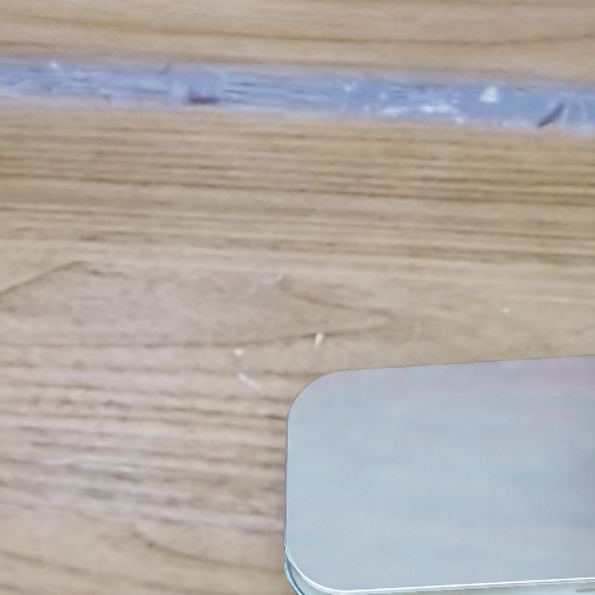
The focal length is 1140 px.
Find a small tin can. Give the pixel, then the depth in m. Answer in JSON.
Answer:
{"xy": [498, 477], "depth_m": 0.258}

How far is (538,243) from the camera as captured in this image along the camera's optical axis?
0.326m

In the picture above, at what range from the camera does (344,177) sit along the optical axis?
1.151 feet

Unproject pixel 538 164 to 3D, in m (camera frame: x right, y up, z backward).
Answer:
(0.074, 0.041, -0.345)

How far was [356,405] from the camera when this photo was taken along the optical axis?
10.81 inches

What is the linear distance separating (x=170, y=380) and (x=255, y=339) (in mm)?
26

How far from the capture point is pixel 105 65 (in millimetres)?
394

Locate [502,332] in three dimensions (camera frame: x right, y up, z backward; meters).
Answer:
(0.056, -0.010, -0.309)

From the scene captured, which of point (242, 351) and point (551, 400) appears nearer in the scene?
point (551, 400)

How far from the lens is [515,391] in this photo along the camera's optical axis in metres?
0.271

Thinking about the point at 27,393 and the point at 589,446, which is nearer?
the point at 589,446

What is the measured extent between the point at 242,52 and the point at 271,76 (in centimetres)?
1.6

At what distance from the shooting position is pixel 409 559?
0.248 m

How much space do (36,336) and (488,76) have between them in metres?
0.164

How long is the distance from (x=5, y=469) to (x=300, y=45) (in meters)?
0.174

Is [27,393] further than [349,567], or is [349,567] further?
[27,393]

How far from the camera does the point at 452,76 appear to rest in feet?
1.222

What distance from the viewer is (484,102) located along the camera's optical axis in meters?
0.363
